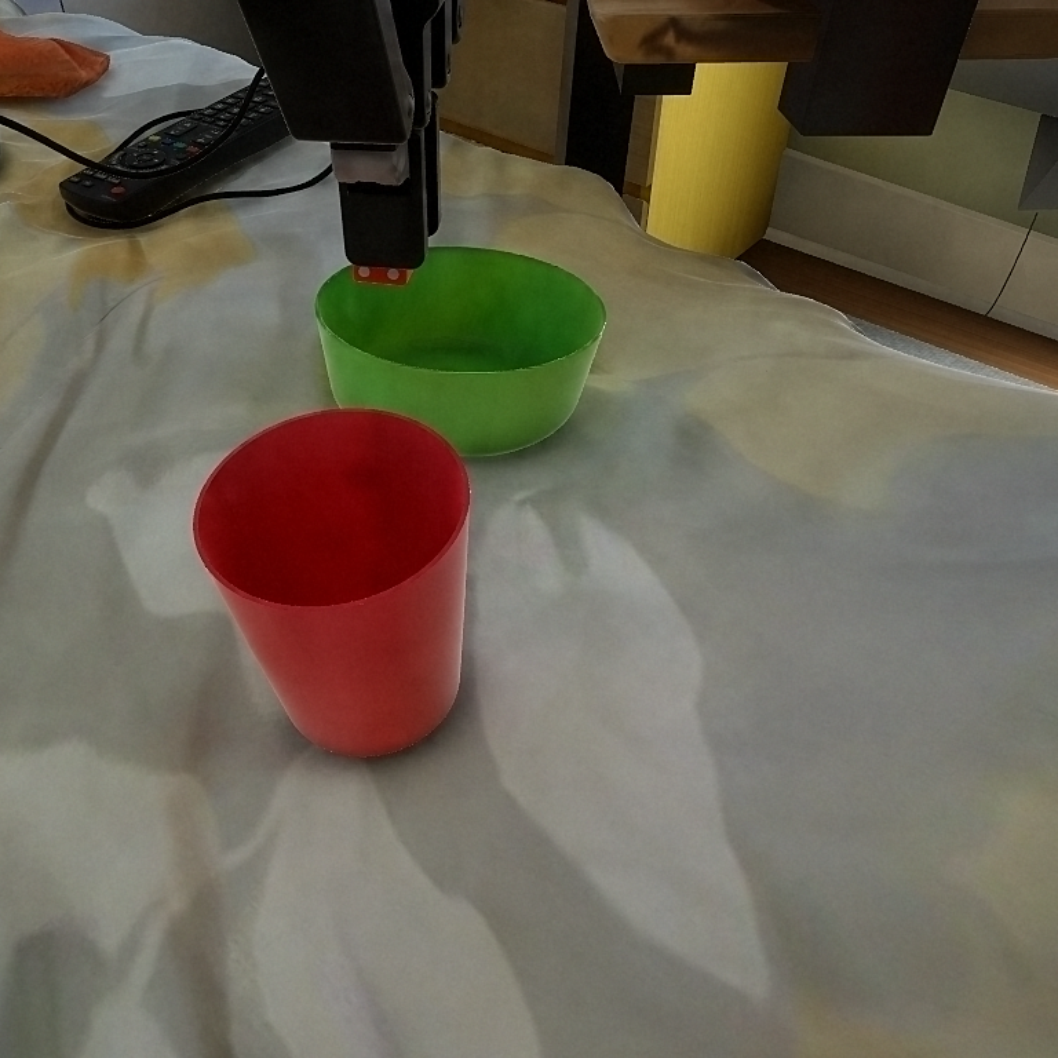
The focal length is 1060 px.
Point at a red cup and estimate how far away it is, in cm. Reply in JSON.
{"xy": [342, 499], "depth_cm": 33.1}
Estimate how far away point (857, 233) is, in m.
1.824
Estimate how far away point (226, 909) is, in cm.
29.0
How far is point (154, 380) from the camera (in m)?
0.472
